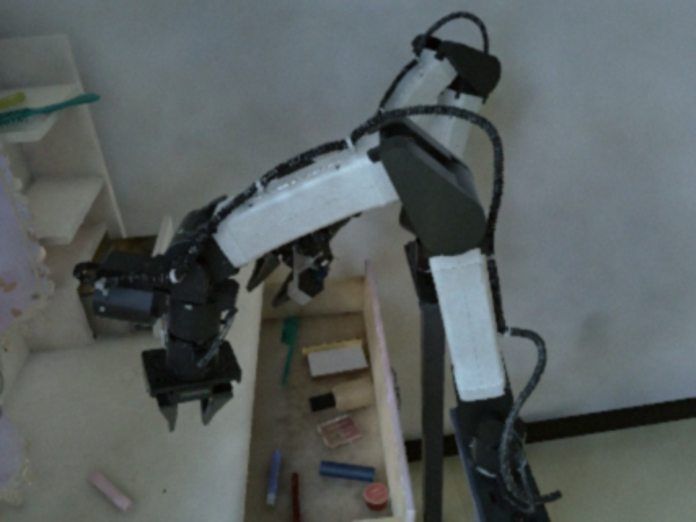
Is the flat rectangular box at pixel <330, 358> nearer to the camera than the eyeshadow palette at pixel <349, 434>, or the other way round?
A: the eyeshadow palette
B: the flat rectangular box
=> A
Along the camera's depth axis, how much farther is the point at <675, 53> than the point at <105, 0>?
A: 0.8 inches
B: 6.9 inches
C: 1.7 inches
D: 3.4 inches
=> B
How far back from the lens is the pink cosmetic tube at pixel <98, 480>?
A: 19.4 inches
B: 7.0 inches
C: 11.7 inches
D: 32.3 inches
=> D
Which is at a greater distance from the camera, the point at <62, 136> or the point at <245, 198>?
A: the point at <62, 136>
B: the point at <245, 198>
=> A
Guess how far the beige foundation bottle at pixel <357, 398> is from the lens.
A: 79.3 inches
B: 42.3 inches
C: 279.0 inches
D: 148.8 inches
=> B
